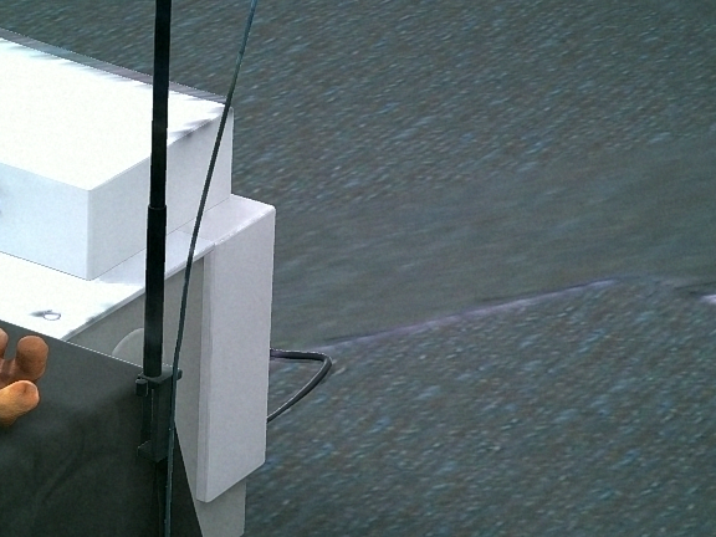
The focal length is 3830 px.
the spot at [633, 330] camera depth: 4.59m
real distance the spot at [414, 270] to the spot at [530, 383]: 0.33m
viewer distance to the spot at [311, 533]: 4.08m
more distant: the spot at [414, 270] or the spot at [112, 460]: The spot at [414, 270]
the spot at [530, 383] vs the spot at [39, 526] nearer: The spot at [39, 526]
